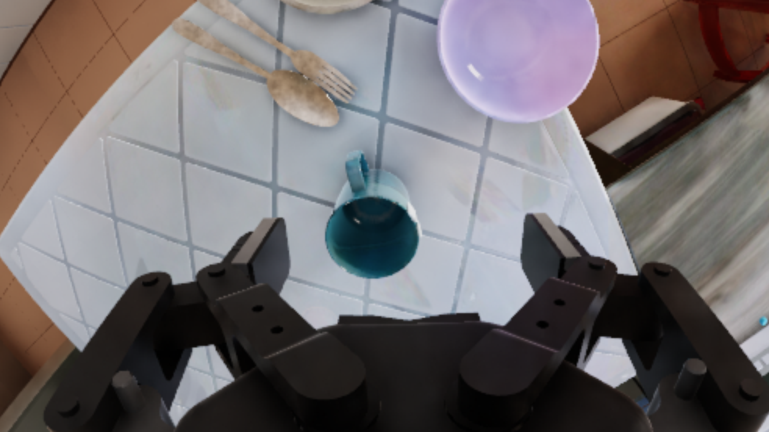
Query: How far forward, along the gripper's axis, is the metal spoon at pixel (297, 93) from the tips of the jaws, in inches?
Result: 11.2 inches
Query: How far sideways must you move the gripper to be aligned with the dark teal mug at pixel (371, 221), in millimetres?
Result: left: 33 millimetres
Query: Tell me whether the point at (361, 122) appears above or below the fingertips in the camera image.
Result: above
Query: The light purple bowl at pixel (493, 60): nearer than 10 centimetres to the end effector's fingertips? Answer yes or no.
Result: no
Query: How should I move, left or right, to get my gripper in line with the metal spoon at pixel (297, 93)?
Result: left
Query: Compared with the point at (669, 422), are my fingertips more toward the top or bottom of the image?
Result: top
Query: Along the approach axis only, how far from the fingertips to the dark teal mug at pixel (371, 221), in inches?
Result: 11.4 inches
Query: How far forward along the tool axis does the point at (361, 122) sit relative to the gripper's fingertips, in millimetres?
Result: 288 millimetres
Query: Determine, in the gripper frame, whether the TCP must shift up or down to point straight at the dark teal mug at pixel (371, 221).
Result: down
